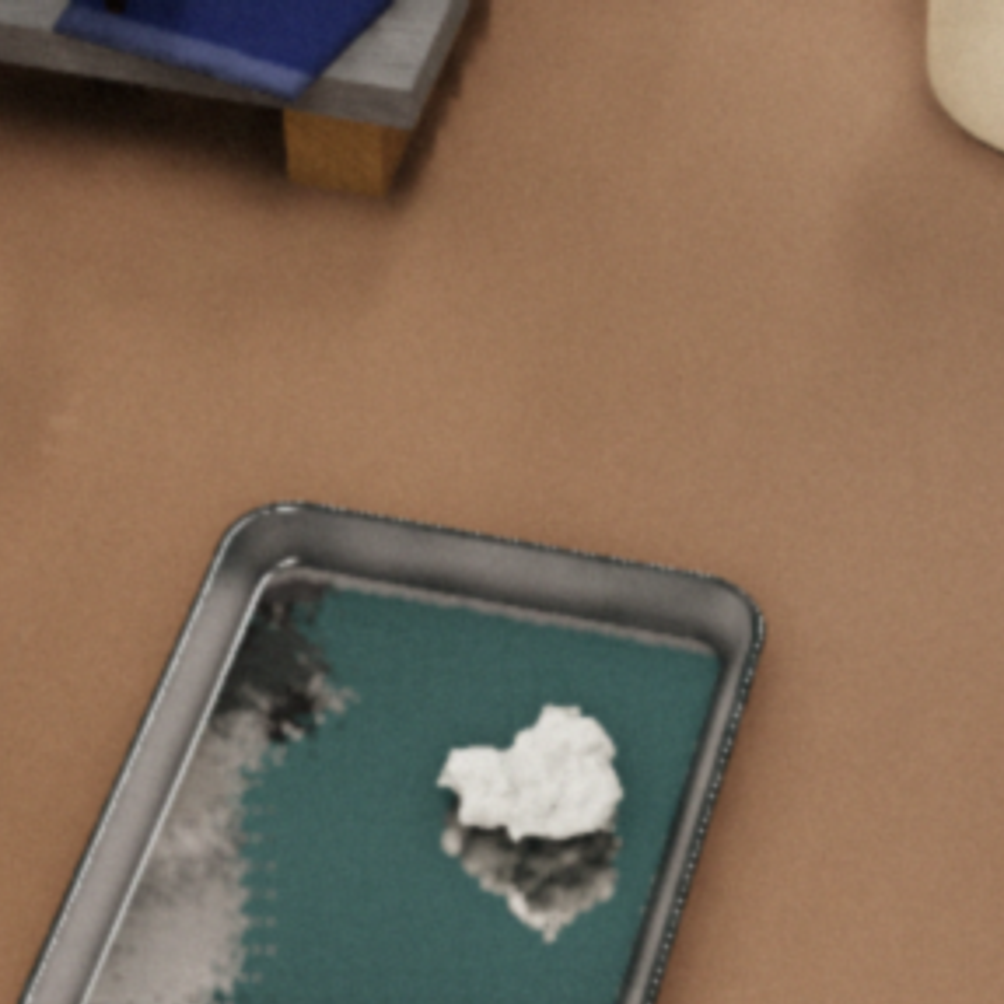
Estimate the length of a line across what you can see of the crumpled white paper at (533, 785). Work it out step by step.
True size ≈ 6.0 cm
Edges: (458, 820), (615, 748)
Size in the image = √((615 - 458)² + (820 - 748)²) = 173 px
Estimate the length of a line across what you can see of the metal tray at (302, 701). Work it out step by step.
True size ≈ 20.3 cm
Edges: (129, 747), (681, 913)
Size in the image = √((681 - 129)² + (913 - 747)²) = 576 px
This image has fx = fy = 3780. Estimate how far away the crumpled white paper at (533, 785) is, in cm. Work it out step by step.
Distance = focal length × true size / size in the image = 3780 × 6.0 / 173 = 131.1 cm
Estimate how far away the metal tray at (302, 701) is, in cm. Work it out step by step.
Distance = focal length × true size / size in the image = 3780 × 20.3 / 576 = 133.2 cm
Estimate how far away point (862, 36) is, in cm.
159.2
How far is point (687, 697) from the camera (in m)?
1.346
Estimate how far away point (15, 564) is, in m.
1.390
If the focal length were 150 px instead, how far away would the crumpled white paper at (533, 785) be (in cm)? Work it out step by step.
Distance = focal length × true size / size in the image = 150 × 6.0 / 173 = 5.2 cm
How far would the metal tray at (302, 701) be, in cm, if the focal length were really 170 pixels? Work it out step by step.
Distance = focal length × true size / size in the image = 170 × 20.3 / 576 = 6.0 cm
